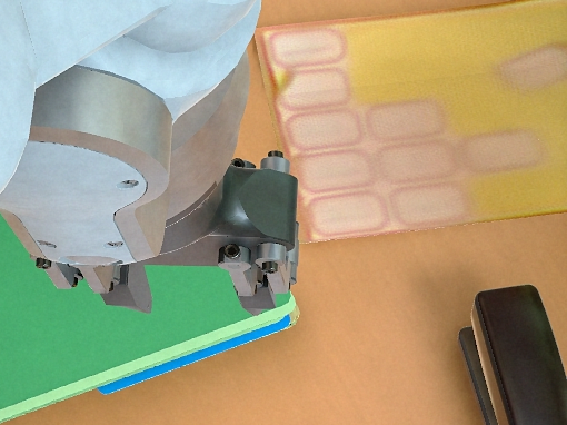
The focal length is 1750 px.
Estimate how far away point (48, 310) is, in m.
0.845
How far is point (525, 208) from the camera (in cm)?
91.5
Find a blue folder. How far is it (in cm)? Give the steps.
Location: (192, 358)
Endpoints: (101, 392), (290, 320)
Size in pixels = sqrt((290 - 101)^2 + (392 - 320)^2) = 202 px
Physical size: about 9.7 cm
Distance = focal length * physical size / size in pixels = 1750 * 9.7 / 202 = 84.0 cm
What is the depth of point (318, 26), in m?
0.981
